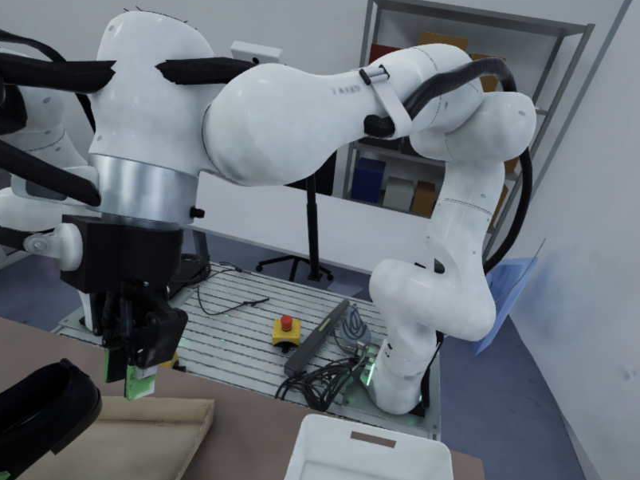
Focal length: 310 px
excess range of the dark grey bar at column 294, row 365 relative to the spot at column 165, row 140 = 20.0 in
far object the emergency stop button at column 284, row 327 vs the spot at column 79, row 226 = the emergency stop button at column 284, row 327
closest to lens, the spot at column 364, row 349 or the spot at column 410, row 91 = the spot at column 410, row 91
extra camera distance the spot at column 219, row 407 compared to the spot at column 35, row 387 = 7.9 in
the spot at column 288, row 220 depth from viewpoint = 55.8 in
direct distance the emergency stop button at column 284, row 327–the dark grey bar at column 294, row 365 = 4.6 in
